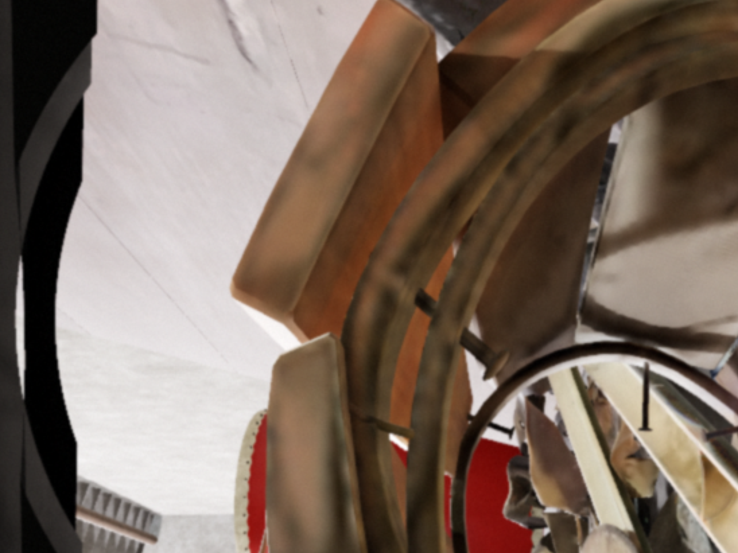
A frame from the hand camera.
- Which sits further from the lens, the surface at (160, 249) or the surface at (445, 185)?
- Farther: the surface at (160, 249)
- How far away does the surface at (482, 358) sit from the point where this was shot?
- It's 0.11 metres away.
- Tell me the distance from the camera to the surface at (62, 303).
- I'd say 1.85 metres.
